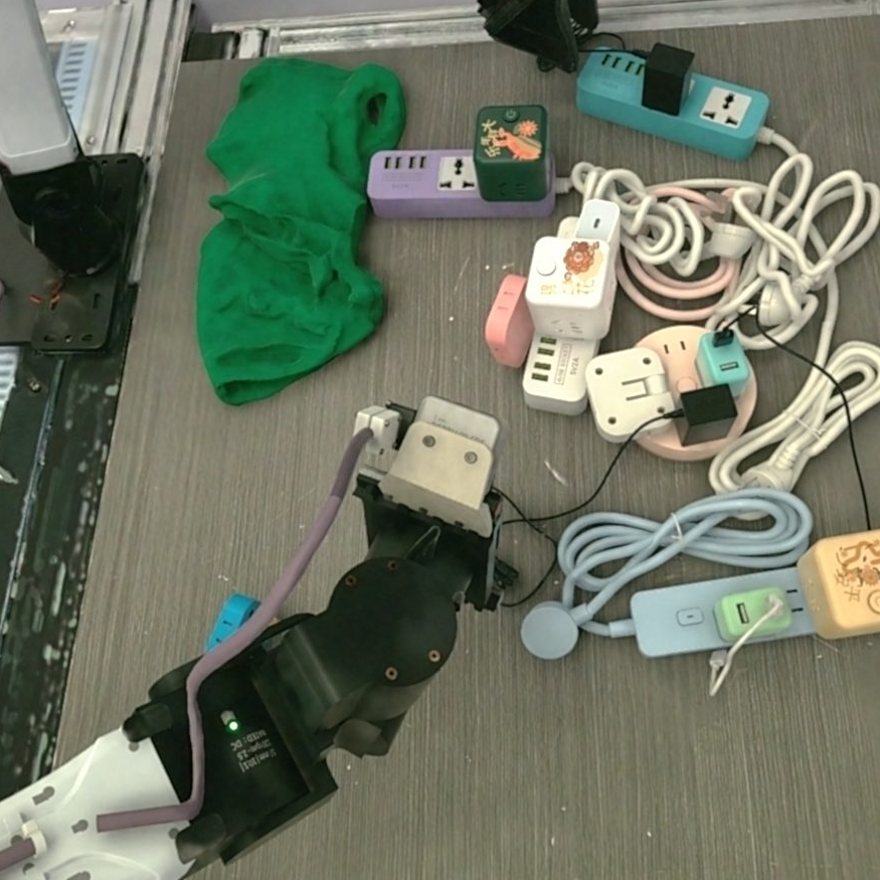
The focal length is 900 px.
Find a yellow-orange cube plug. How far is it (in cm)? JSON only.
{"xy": [844, 566], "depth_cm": 55.9}
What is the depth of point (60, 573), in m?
0.724
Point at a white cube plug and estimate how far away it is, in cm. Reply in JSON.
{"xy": [567, 307], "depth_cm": 64.8}
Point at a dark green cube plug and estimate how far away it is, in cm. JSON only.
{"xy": [518, 154], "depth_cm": 69.7}
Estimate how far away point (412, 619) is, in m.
0.379
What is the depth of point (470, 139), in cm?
81.8
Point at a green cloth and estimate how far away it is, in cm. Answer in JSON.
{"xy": [302, 260], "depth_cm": 75.1}
